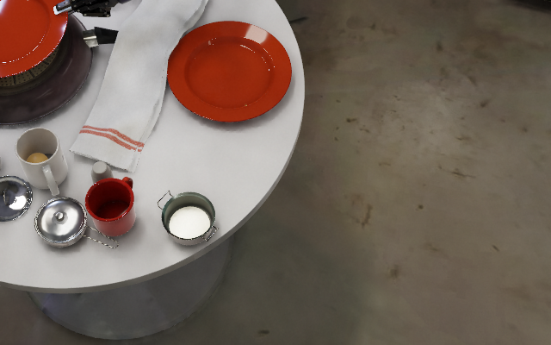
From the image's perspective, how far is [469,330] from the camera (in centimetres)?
242.0

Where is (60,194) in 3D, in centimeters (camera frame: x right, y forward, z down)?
(-41.4, 175.9, 4.2)

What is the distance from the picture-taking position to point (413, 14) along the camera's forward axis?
2946 mm

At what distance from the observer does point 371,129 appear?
2723mm

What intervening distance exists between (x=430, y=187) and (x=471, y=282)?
0.31 m

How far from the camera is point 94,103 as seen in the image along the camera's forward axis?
6.117ft

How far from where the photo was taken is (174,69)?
1884 millimetres

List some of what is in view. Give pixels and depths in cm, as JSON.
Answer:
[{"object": "shiny metal cookware", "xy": [50, 219], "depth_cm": 169.3}, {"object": "white towel", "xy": [142, 60], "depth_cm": 190.4}, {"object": "metal container", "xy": [193, 216], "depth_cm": 174.1}, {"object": "small steel pan", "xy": [51, 243], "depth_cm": 169.0}, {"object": "red plate", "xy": [199, 73], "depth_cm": 190.1}, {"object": "red mug", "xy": [113, 214], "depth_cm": 173.6}]

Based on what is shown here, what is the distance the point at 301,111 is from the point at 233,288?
75.5 cm

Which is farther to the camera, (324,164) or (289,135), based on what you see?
(324,164)

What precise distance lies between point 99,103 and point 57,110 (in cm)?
8.6

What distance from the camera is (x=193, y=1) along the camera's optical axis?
2.00 m

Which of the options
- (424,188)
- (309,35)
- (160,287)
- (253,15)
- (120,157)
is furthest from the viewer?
(309,35)

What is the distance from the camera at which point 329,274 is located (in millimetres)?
2488

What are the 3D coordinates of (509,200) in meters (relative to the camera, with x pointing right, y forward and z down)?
(0.671, 2.618, 0.080)

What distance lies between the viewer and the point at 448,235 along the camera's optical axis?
2.56 m

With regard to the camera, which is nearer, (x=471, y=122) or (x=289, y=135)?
(x=289, y=135)

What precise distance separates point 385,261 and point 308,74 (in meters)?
0.66
